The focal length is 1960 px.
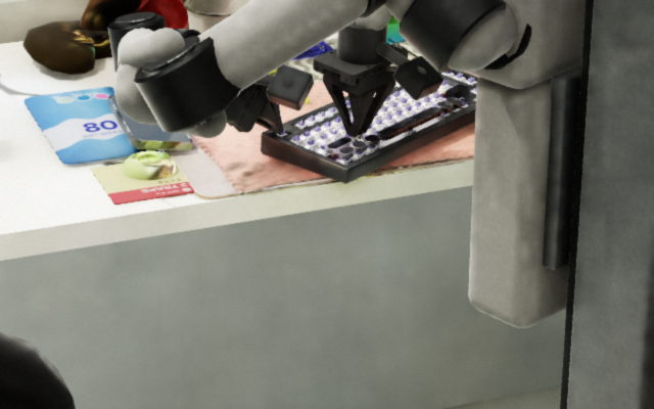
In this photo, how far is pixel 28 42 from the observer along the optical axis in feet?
8.686

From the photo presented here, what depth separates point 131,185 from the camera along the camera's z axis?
2.295 m

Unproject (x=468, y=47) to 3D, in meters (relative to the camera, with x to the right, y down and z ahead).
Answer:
(0.139, -0.155, 1.929)

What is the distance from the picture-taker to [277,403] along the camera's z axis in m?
3.148

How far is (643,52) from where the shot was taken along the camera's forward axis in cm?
193.6

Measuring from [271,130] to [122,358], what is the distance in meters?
0.767

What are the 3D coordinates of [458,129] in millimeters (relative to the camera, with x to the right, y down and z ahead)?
(163, -93, 2435)

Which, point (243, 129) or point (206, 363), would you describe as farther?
point (206, 363)

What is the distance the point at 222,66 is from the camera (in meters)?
1.875

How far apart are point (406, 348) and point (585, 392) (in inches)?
42.33

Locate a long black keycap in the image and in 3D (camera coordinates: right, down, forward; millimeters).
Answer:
(429,116), at (126, -108, 2397)

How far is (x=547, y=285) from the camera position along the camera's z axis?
2.130 m

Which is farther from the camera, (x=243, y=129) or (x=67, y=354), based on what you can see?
(x=67, y=354)

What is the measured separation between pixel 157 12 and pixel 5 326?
1.816 feet

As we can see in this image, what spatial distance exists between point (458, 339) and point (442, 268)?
0.141 meters

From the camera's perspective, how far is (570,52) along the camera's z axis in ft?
6.694

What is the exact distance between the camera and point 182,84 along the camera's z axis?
185.7 cm

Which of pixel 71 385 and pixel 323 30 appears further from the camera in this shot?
pixel 71 385
